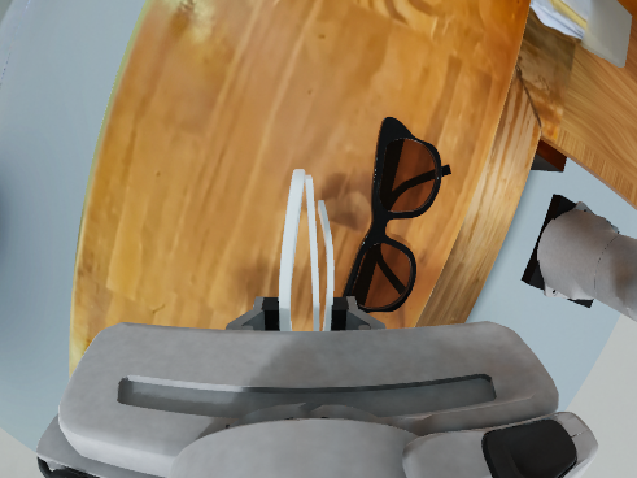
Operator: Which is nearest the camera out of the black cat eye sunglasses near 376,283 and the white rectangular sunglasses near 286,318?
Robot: The white rectangular sunglasses, it seems.
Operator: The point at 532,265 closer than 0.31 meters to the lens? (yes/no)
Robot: no
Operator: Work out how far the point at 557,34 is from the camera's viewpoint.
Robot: 0.464 meters.
